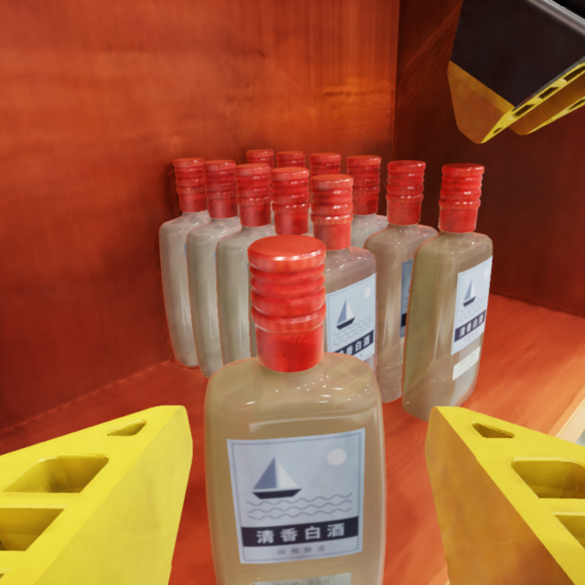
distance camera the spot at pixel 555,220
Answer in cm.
41.9 cm
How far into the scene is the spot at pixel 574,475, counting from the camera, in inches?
2.6 in
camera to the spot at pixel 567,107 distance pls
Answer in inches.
9.4 in
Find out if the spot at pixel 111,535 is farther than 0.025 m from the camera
yes
